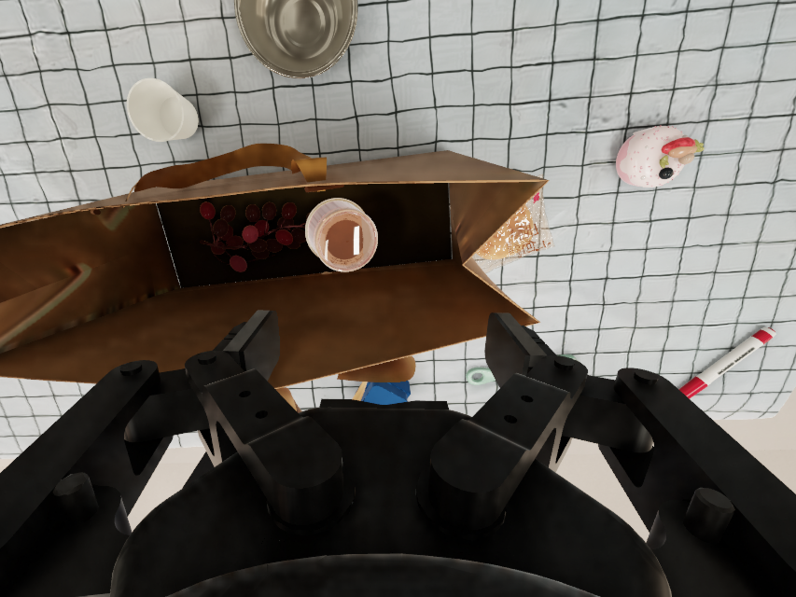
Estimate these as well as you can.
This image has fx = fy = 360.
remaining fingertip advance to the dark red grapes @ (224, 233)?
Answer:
31.6 centimetres.
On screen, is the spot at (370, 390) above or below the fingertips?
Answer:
Below.
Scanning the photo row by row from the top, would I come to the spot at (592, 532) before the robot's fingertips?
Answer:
No.
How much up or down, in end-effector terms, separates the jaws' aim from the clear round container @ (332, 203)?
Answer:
Up 2.2 centimetres.
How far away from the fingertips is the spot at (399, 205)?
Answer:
34.9 centimetres.
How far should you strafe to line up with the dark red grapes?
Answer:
Left 20.0 centimetres.
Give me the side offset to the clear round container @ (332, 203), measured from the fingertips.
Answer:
Left 5.9 centimetres.
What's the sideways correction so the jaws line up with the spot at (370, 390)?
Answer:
Left 1.1 centimetres.
